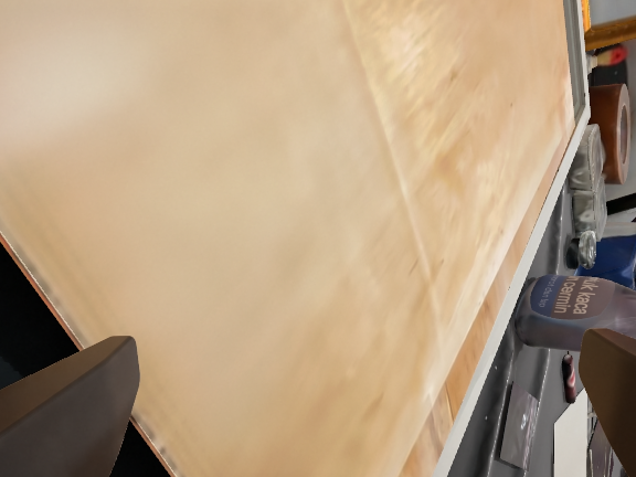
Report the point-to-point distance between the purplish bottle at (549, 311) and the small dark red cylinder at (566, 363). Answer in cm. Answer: 22.4
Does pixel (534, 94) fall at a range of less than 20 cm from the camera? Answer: no
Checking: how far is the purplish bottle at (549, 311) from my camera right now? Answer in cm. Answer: 50.5
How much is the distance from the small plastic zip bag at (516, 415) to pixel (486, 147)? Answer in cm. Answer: 27.3
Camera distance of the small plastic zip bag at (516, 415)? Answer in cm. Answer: 51.9
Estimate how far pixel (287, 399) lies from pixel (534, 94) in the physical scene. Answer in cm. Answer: 38.7
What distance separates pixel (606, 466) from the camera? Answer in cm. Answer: 101.6
